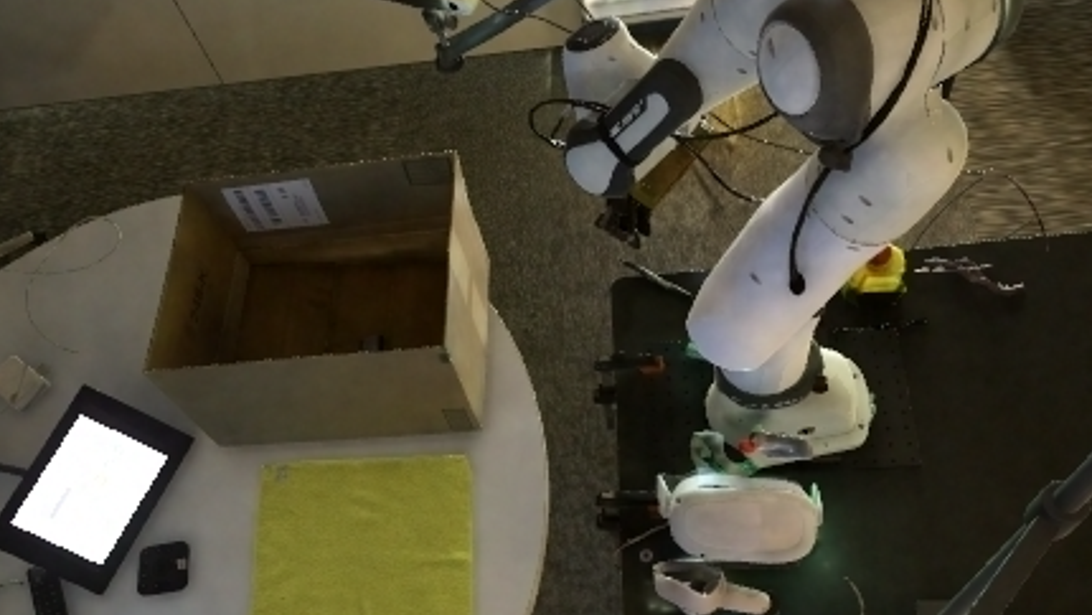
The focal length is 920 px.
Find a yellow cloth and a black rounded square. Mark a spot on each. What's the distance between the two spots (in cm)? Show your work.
Yellow cloth: pixel (366, 552), depth ≈ 146.9 cm
Black rounded square: pixel (161, 573), depth ≈ 150.1 cm
Difference in the image plane ≈ 34.2 cm
Depth difference = 150.1 − 146.9 = 3.2 cm
Straight-line distance = √(difference in the image plane² + depth difference²) = √(34.2² + 3.2²) = 34.3 cm
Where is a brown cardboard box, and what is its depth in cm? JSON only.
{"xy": [333, 255], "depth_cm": 171.2}
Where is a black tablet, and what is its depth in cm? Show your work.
Position in the image: (85, 517)
Opposite edges: (42, 568), (137, 409)
Size in pixels = √((137 − 42)² + (568 − 409)²) = 185 px
Physical size ≈ 29.9 cm
Distance from the camera = focal length × physical size ÷ size in pixels = 920 × 29.9 ÷ 185 = 148.7 cm
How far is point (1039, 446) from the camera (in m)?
1.274
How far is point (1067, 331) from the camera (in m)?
1.341
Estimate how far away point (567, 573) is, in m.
2.158
